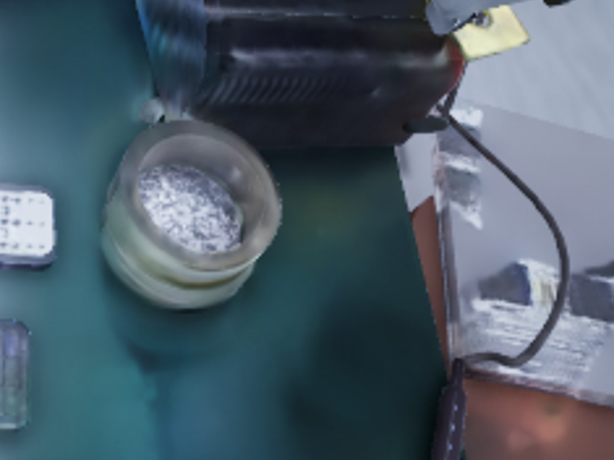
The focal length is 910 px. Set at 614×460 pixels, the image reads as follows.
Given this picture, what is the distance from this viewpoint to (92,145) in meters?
0.514

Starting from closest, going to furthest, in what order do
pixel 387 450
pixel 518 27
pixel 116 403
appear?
1. pixel 116 403
2. pixel 387 450
3. pixel 518 27

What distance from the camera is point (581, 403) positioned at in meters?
0.993

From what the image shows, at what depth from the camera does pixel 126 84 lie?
1.788 feet

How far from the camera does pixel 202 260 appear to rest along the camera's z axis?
45.6cm

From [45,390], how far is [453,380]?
233 mm

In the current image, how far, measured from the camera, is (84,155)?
50.9 cm

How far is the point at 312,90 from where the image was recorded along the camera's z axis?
52.1 cm

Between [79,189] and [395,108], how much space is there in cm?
20.2

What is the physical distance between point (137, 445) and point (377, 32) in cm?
26.1

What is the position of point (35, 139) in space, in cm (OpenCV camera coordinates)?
(-15.4, -5.1, 49.9)

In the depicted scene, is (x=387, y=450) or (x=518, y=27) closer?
(x=387, y=450)

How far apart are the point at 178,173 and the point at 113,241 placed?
0.057 m

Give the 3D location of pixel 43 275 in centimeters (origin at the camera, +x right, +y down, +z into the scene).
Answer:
(-13.8, 2.4, 46.3)

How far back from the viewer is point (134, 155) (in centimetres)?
46.8

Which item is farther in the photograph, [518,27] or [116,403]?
[518,27]

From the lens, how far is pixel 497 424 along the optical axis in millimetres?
935
